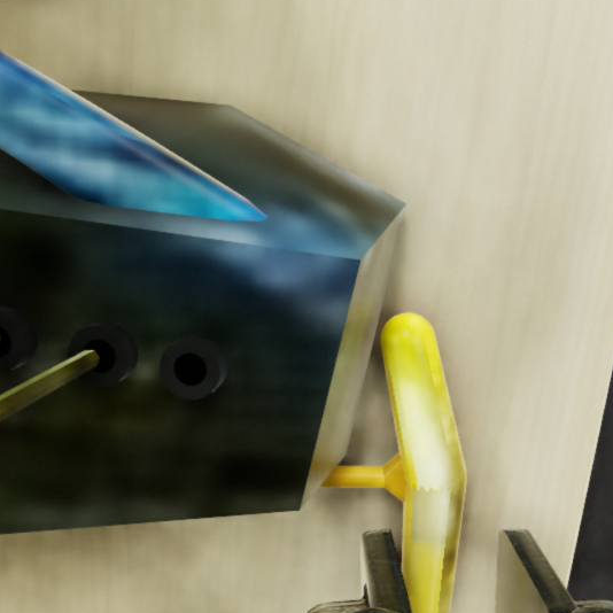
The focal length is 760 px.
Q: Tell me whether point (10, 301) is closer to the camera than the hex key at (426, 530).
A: Yes
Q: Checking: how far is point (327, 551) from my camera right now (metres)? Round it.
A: Approximately 0.18 m
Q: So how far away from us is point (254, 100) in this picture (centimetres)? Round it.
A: Approximately 16 cm
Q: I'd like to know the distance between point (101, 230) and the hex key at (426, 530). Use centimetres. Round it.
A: Approximately 9 cm
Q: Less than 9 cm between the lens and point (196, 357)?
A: No
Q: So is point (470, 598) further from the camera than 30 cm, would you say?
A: No
